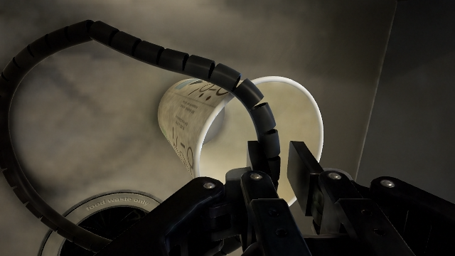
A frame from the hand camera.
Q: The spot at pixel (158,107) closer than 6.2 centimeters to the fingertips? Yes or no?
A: no
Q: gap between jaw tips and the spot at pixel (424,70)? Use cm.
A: 25.4
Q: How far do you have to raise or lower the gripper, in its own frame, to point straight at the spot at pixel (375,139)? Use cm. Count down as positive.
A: 6.9
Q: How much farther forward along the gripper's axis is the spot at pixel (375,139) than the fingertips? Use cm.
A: 19.0
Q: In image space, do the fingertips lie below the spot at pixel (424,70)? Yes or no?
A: yes
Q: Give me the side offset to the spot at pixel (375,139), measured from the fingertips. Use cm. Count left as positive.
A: -15.8
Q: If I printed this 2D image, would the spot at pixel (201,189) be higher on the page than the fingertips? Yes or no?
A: no
